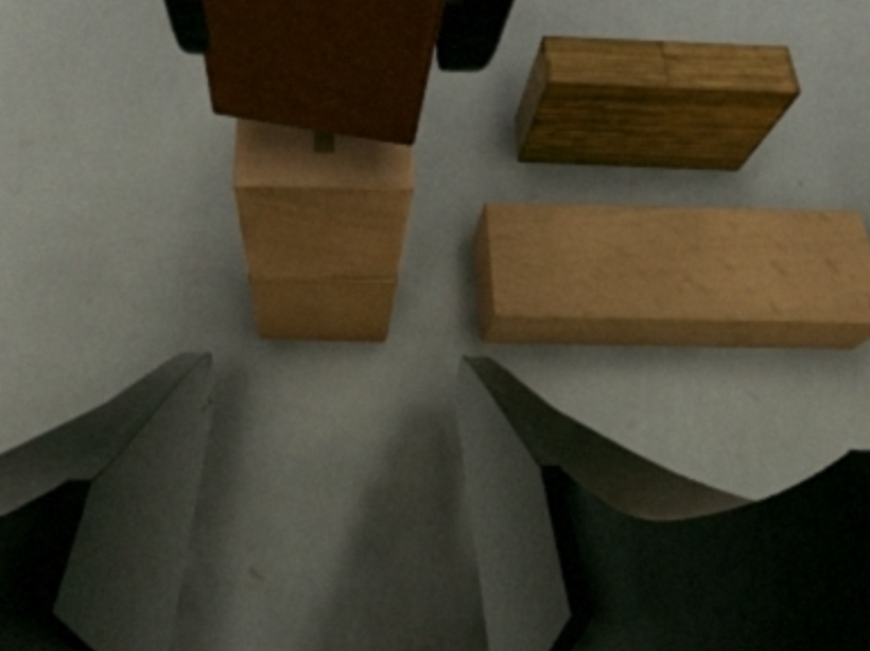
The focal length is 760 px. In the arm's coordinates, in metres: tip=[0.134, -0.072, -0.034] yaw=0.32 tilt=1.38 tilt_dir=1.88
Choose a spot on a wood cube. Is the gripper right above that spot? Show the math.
Wood cube: at (324, 306)
Spot straight below the gripper: (327, 407)
Gap right in the picture ≈ -0.001 m
Gap up in the picture ≈ 0.015 m
Picture right, in the arm's axes = (cos(yaw), sin(yaw)) = (cos(0.32), sin(0.32)) = (0.949, 0.315)
Picture up, in the arm's axes = (-sin(yaw), cos(yaw)) = (-0.315, 0.949)
Move = gap right * picture right + gap up * picture up = -0.001 * (0.949, 0.315) + 0.015 * (-0.315, 0.949) = (-0.006, 0.014) m
Goal = tip + move = (0.134, -0.072) + (-0.006, 0.014) = (0.128, -0.058) m
Distance to move = sqrt((-0.006)^2 + 0.014^2) = 0.015 m
Lined up (within 0.02 m)? 0.015 < 0.02, so yes
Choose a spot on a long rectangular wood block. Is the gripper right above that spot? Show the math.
Long rectangular wood block: at (656, 263)
Spot straight below the gripper: (327, 407)
Gap right in the picture ≈ 0.073 m
Gap up in the picture ≈ 0.030 m
Picture right, in the arm's axes = (cos(yaw), sin(yaw)) = (cos(0.32), sin(0.32)) = (0.949, 0.315)
Picture up, in the arm's axes = (-sin(yaw), cos(yaw)) = (-0.315, 0.949)
Move = gap right * picture right + gap up * picture up = 0.073 * (0.949, 0.315) + 0.030 * (-0.315, 0.949) = (0.060, 0.051) m
Goal = tip + move = (0.134, -0.072) + (0.060, 0.051) = (0.194, -0.021) m
Distance to move = sqrt(0.060^2 + 0.051^2) = 0.079 m
Lined up (within 0.02 m)? 0.079 >= 0.02, so no
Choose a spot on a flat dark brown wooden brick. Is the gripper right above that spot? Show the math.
Flat dark brown wooden brick: at (658, 82)
Spot straight below the gripper: (327, 407)
Gap right in the picture ≈ 0.075 m
Gap up in the picture ≈ 0.070 m
Picture right, in the arm's axes = (cos(yaw), sin(yaw)) = (cos(0.32), sin(0.32)) = (0.949, 0.315)
Picture up, in the arm's axes = (-sin(yaw), cos(yaw)) = (-0.315, 0.949)
Move = gap right * picture right + gap up * picture up = 0.075 * (0.949, 0.315) + 0.070 * (-0.315, 0.949) = (0.049, 0.090) m
Goal = tip + move = (0.134, -0.072) + (0.049, 0.090) = (0.183, 0.018) m
Distance to move = sqrt(0.049^2 + 0.090^2) = 0.102 m
Lined up (within 0.02 m)? 0.102 >= 0.02, so no
